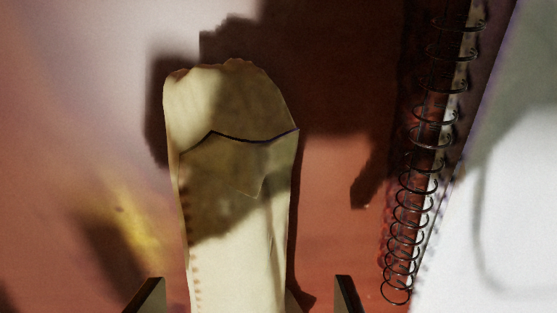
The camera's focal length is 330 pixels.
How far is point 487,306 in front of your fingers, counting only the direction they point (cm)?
4.5 centimeters
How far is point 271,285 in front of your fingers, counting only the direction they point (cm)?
1.3 centimeters
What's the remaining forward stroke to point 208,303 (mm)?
6 millimeters
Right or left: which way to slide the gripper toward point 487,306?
right
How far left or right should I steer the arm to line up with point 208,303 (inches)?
left 0.9 inches
